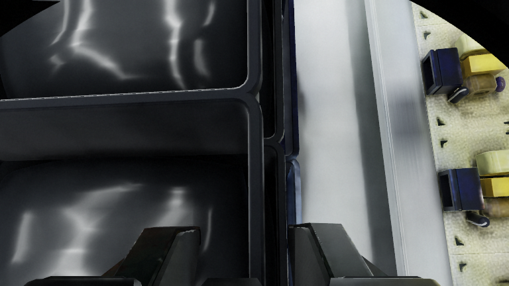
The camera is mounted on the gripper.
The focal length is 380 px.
left or right from the gripper to the metal rail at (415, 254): right
wrist-cam TCP alignment to the point at (40, 194): left by 7.0 cm / up by 0.7 cm
which closer to hand, the point at (195, 34) or the point at (399, 253): the point at (195, 34)
the metal rail forward separation from the fingertips along the gripper's axis: 7.8 cm
